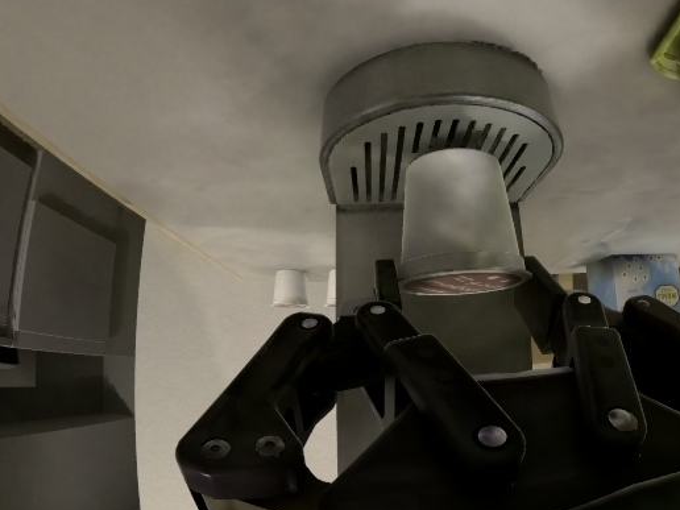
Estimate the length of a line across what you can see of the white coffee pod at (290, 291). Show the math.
Real size ≈ 4.8 cm
Opposite edges: (290, 269), (290, 308)
Size in the image = 308 - 269 = 39 px
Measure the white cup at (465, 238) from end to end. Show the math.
Real size ≈ 5.3 cm
Opposite edges: (465, 148), (465, 293)
Size in the image = 293 - 148 = 145 px
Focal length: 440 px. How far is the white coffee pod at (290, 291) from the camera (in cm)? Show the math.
Depth = focal length · real size / size in the image = 440 · 4.8 / 39 = 54.2 cm
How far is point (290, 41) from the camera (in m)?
0.148
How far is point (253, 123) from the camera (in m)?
0.204
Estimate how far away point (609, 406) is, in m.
0.069
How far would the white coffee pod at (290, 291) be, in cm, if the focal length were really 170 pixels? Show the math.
Depth = focal length · real size / size in the image = 170 · 4.8 / 39 = 20.9 cm
